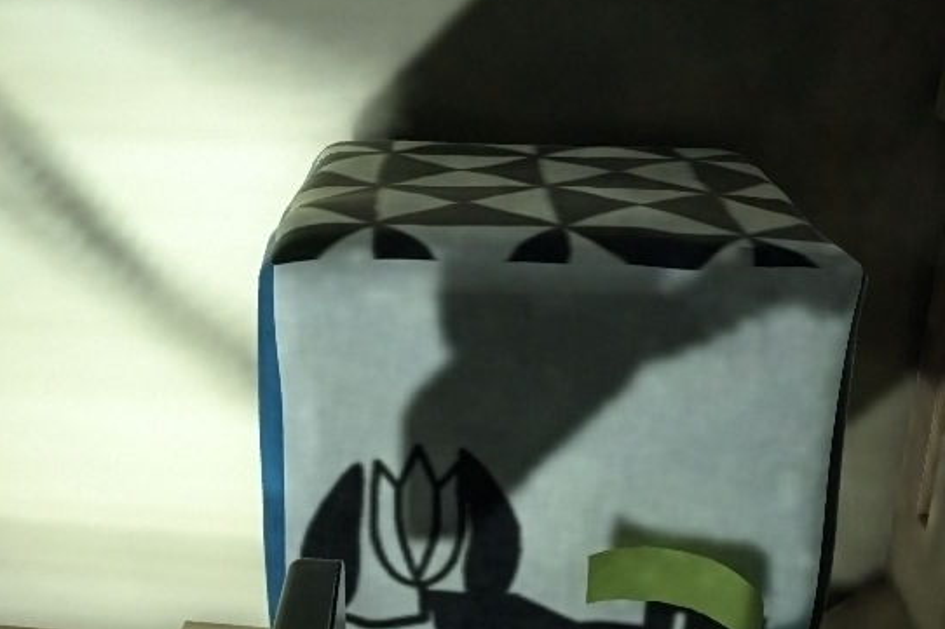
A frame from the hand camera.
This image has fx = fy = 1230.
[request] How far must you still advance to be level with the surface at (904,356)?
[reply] 3.2 inches or so.
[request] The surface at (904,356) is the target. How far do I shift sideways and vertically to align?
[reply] Approximately 2.4 inches right and 0.3 inches up.
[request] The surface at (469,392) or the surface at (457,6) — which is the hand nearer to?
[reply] The surface at (469,392) sits closer.
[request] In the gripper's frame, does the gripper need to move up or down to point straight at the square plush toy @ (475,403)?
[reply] Move up.
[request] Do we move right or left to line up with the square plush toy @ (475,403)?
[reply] Pretty sure it's left.
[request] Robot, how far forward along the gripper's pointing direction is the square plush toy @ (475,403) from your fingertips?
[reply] About 0.2 inches.
